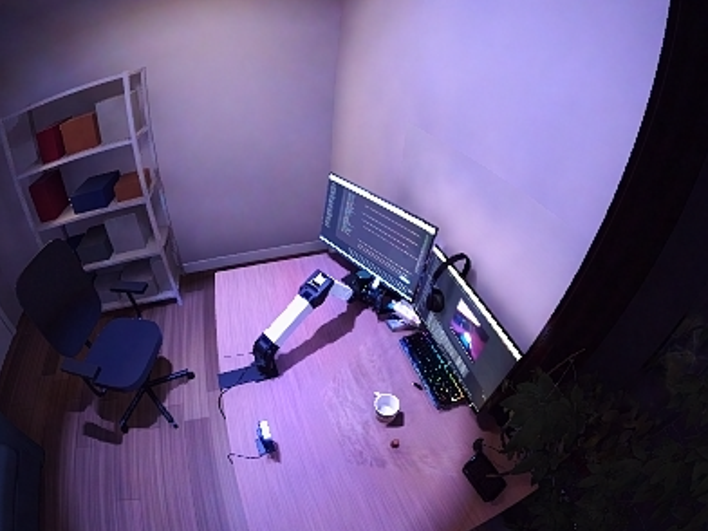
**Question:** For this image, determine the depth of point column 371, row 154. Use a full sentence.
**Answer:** In camera coordinates, point column 371, row 154 has a depth of 5.9 ft.

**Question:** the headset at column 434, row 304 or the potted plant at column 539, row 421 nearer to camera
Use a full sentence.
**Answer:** Between the potted plant at column 539, row 421 and the headset at column 434, row 304, the nearer to the camera turns out to be the potted plant.

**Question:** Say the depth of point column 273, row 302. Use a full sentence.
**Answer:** The estimated depth of point column 273, row 302 from the camera is 4.9 ft.

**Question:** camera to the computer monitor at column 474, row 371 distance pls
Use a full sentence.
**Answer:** The scene depth at the computer monitor at column 474, row 371 is 3.2 ft.

